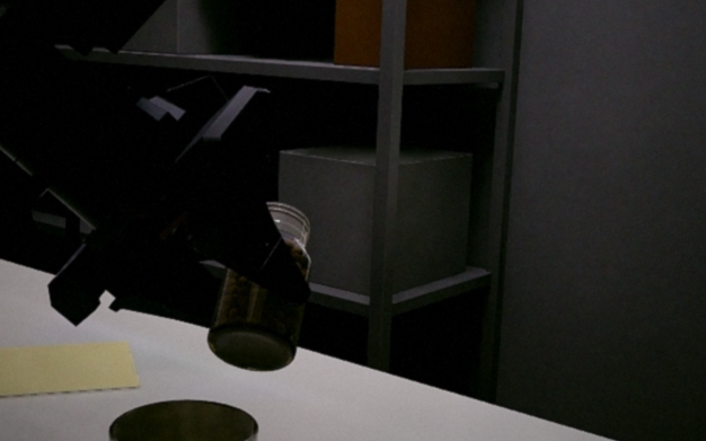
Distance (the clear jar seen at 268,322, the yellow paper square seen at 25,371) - 39 centimetres
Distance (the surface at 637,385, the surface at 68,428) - 146 centimetres
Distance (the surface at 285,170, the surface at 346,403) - 119 centimetres
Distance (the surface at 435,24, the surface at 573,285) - 60 centimetres
